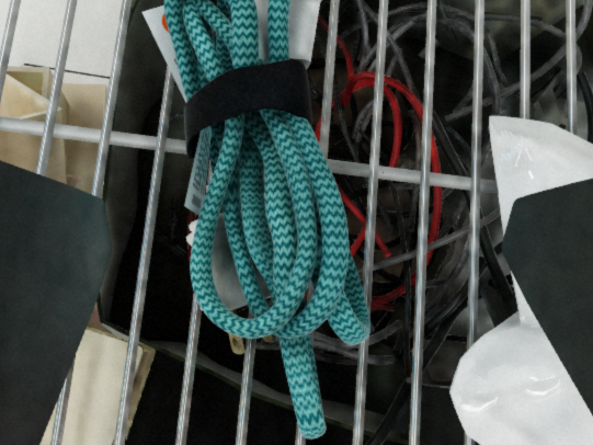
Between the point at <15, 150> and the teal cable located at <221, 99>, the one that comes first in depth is the teal cable located at <221, 99>.
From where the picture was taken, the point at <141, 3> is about 12.0 inches away.
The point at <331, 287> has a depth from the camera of 6.6 inches.
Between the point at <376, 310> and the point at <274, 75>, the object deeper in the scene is the point at <376, 310>.
